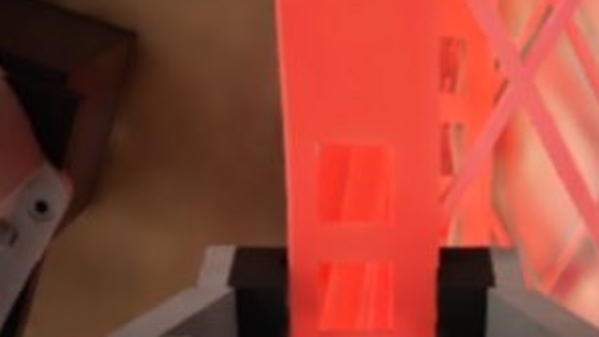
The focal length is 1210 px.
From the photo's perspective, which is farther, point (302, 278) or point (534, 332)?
point (302, 278)

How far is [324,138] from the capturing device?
7.61 inches

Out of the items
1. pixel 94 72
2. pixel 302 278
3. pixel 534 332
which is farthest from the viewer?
pixel 94 72

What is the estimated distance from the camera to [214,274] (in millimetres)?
201

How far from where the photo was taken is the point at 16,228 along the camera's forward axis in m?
0.734

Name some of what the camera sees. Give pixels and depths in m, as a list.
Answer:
- red plastic lattice crate lid (358,14): 0.184 m

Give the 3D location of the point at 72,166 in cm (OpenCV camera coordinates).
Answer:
(-15.5, -0.1, 84.1)

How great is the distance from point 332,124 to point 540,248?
133 mm

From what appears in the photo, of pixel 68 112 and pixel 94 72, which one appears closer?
pixel 68 112

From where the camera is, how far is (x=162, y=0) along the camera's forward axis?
890mm

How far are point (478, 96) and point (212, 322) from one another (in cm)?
12.5

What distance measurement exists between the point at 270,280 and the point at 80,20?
0.708m

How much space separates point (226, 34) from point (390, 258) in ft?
2.300

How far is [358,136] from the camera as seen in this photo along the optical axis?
0.193 m

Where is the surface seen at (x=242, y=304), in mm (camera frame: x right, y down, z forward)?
(-9, 22, 198)

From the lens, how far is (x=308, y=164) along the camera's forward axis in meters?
0.195

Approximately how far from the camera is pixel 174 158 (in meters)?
0.922

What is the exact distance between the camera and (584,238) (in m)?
0.307
